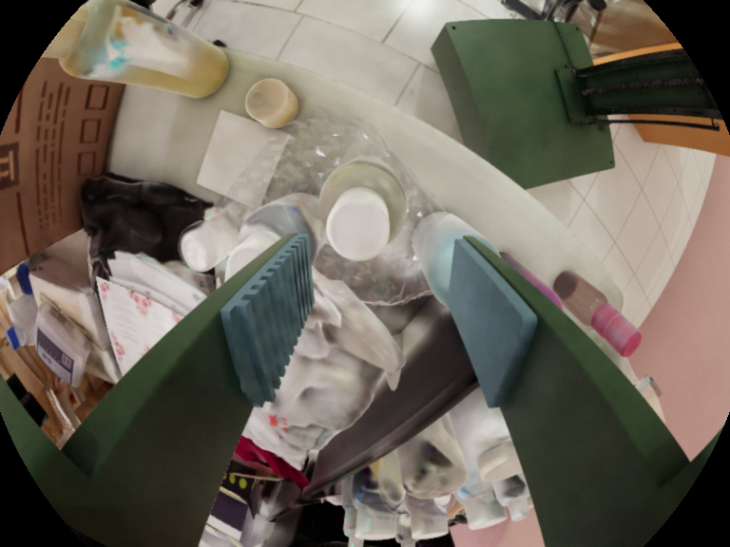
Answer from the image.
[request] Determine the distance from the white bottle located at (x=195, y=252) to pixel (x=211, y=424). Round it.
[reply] 23cm.
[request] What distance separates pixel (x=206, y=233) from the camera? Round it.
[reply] 21cm.
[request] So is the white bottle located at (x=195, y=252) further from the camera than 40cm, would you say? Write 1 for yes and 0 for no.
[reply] 0
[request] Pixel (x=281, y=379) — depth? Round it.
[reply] 21cm.
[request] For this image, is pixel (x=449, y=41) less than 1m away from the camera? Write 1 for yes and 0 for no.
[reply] 1
